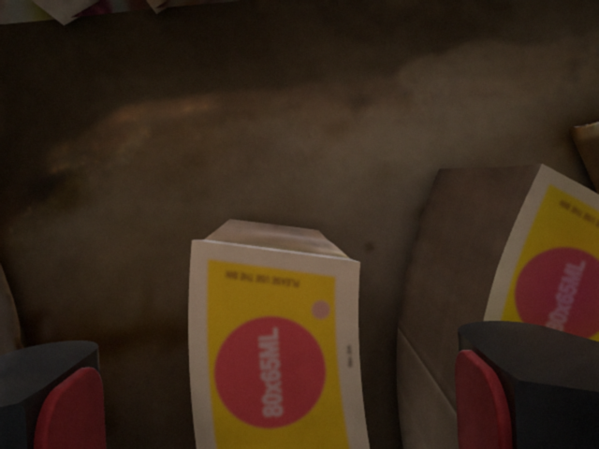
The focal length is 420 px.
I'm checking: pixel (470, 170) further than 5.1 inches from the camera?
Yes.
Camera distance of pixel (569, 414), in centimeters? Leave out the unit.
7.6
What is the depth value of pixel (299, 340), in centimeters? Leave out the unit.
13.9
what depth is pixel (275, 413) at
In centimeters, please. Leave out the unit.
13.8
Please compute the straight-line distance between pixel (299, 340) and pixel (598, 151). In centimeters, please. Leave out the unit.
21.0
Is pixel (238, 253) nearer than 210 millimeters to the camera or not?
Yes.
